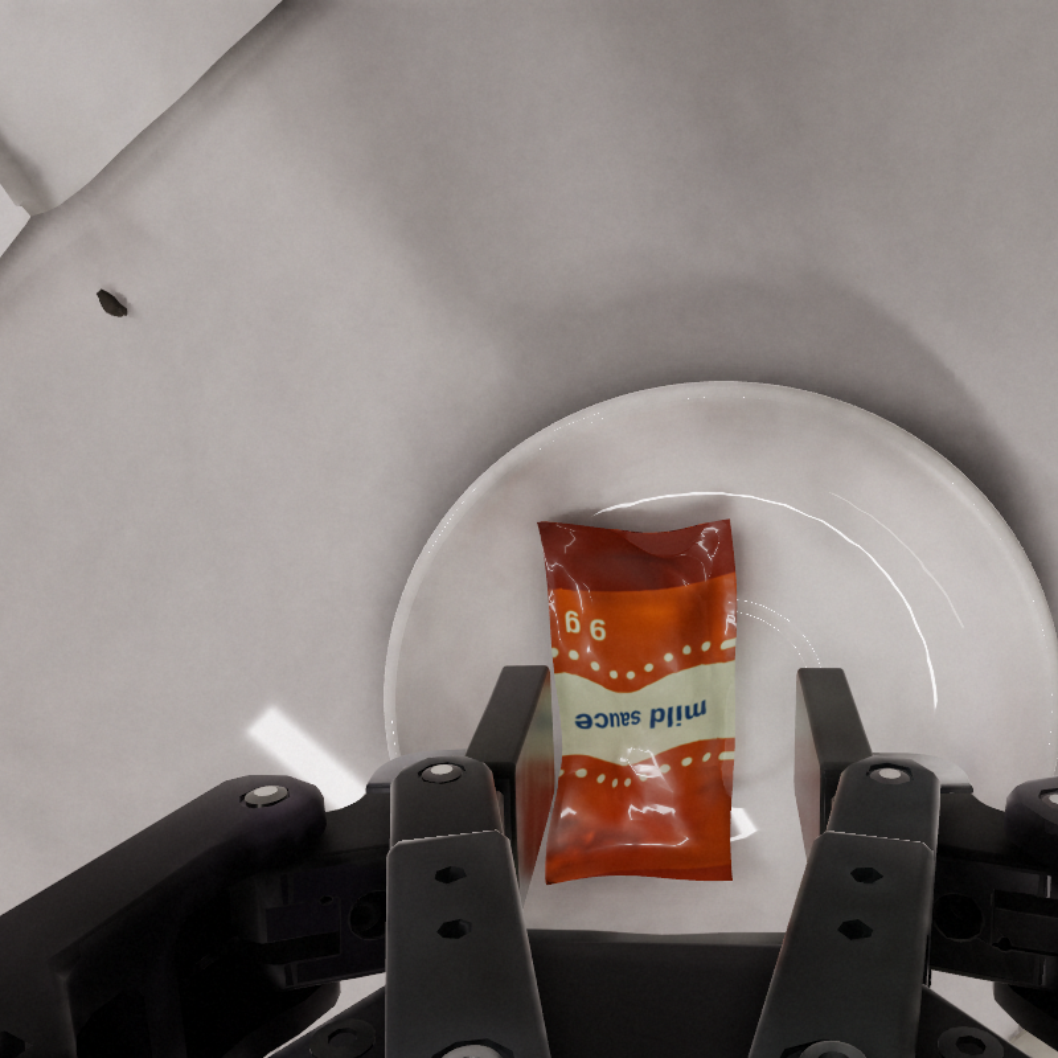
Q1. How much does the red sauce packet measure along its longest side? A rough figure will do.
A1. Roughly 0.07 metres.

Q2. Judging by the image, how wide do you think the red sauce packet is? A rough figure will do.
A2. Roughly 0.03 metres.

